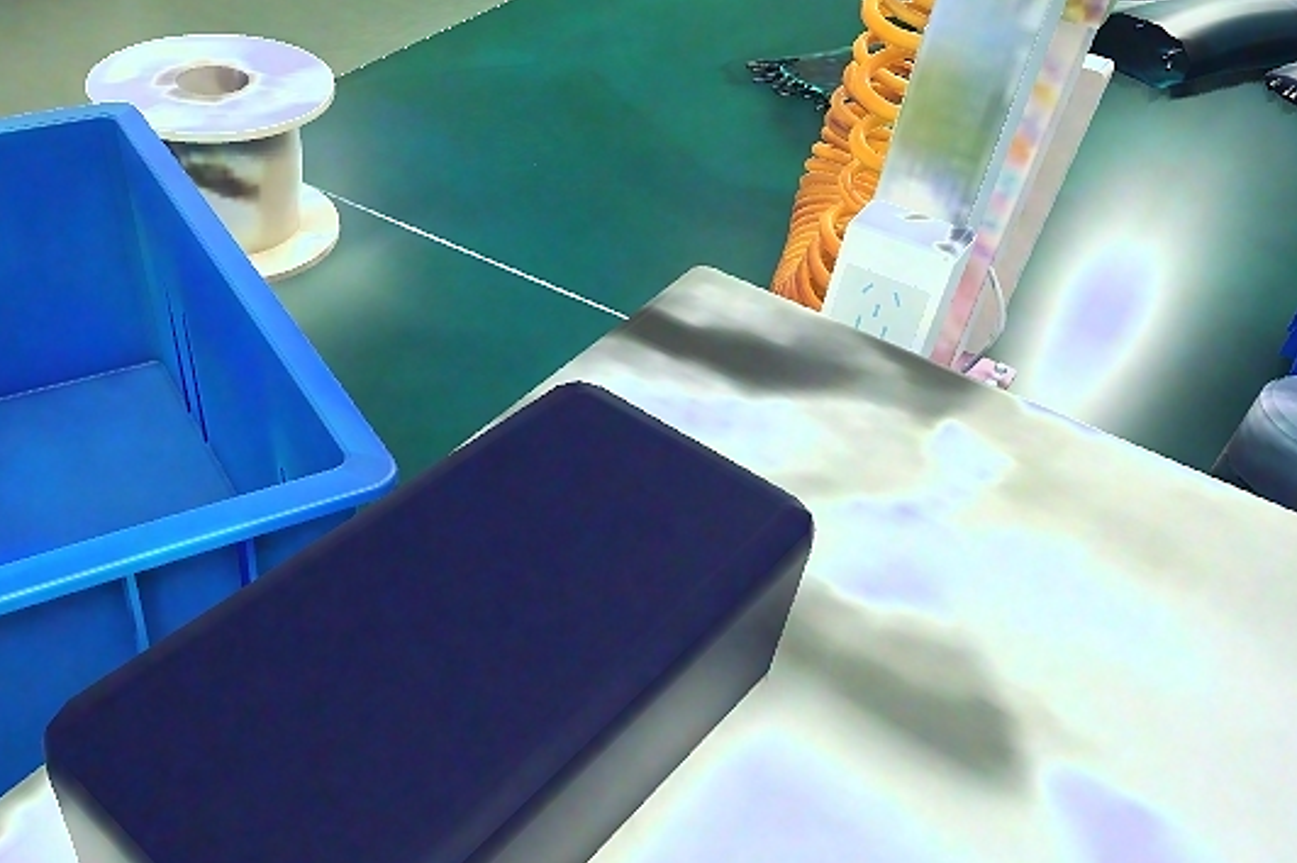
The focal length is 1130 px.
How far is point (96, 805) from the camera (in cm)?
11.3
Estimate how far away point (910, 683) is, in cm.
16.7
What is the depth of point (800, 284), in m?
0.696
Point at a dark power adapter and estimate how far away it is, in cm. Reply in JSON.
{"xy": [210, 791], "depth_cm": 11.3}
